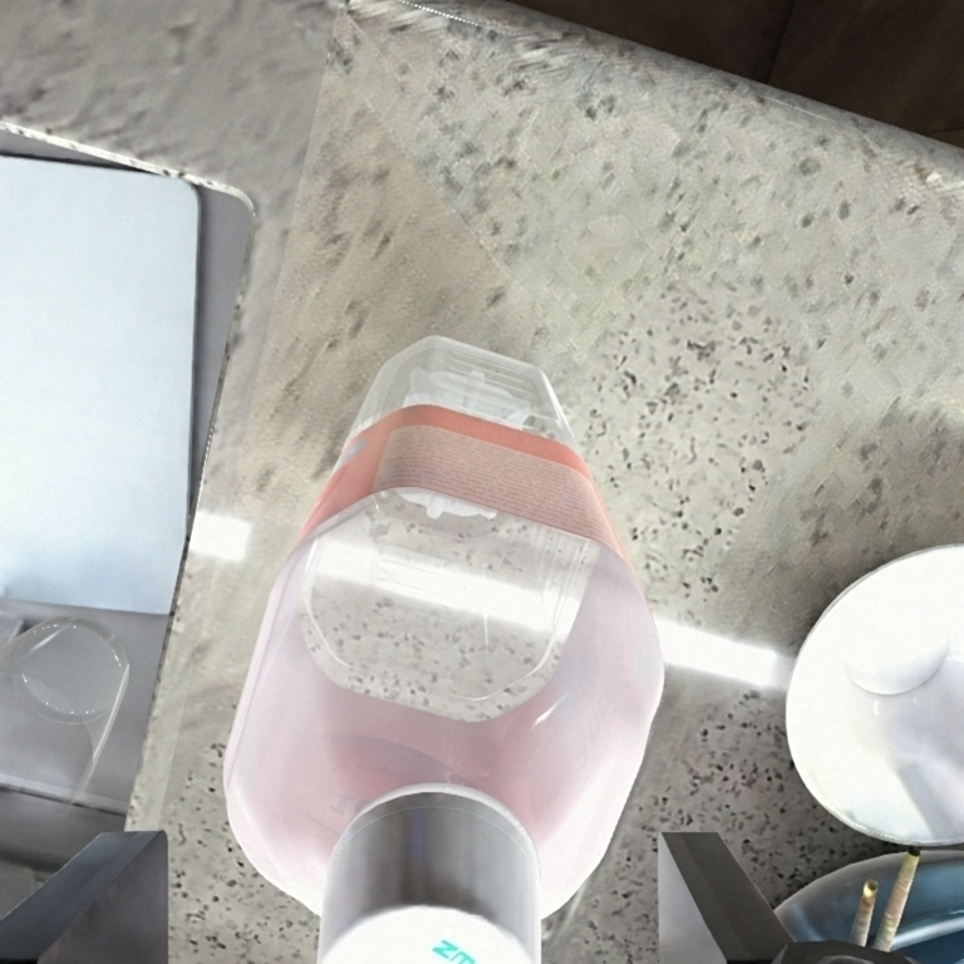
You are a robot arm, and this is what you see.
Say whether the chopstick at pixel (904, 876) is left of the gripper. True or false?
False
Say whether the point at (224, 532) is left of the gripper. True or false?
True
Say whether the point at (652, 738) is left of the gripper. True or false?
False
